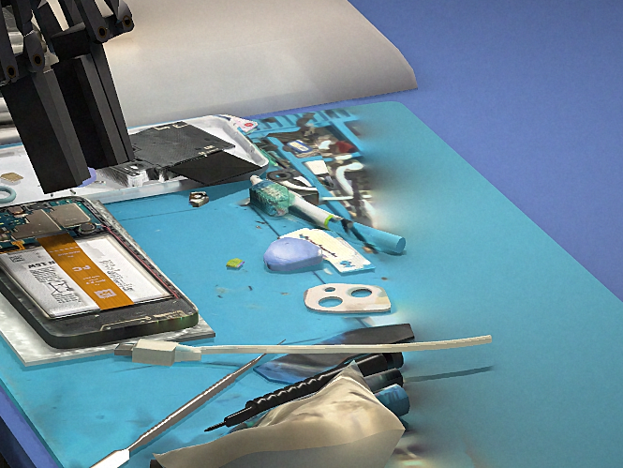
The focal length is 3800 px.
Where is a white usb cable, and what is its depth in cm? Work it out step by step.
Pixel: (153, 352)
Opposite edges: (114, 353), (438, 349)
Apparent size = sqrt((438 - 114)^2 + (353 - 349)^2) = 324 px
Real size: about 14.9 cm
Distance from the camera = focal length * real size / apparent size = 3800 * 14.9 / 324 = 174.8 cm
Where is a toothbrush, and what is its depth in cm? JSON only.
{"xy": [278, 200], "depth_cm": 189.8}
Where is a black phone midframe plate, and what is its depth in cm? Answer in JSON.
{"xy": [181, 158], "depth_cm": 194.5}
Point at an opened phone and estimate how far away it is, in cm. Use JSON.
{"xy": [47, 279], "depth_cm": 180.1}
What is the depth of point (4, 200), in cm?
190.7
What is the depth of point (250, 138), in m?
2.000
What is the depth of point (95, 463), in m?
1.639
